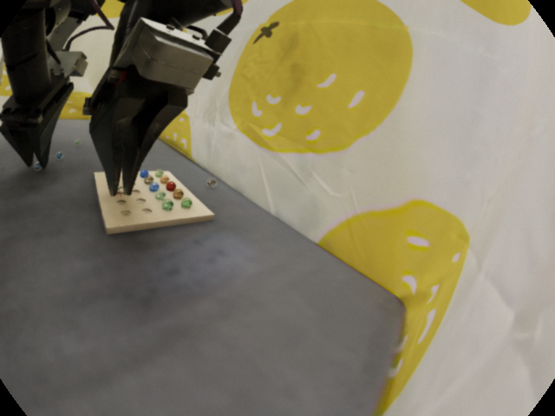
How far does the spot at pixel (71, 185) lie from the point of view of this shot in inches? 7.8 inches.
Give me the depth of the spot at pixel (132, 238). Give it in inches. 6.8 inches.
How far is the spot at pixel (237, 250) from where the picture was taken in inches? 8.5 inches.
